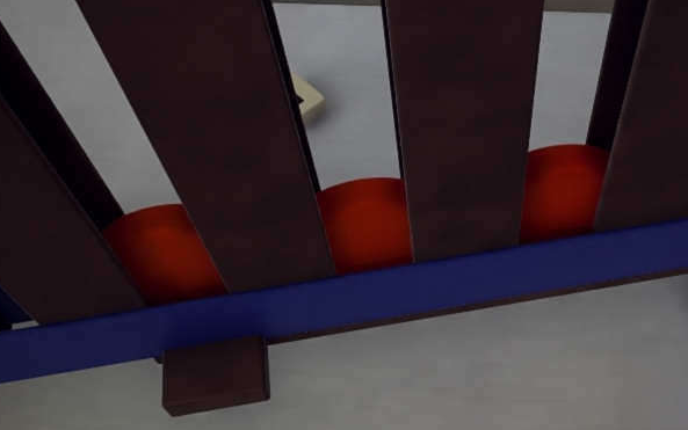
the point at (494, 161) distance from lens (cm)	11.9
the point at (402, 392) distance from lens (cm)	19.8
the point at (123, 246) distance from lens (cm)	13.3
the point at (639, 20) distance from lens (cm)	11.2
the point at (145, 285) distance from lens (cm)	14.3
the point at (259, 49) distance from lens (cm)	9.7
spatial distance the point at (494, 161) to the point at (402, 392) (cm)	9.7
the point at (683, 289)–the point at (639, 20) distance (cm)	11.6
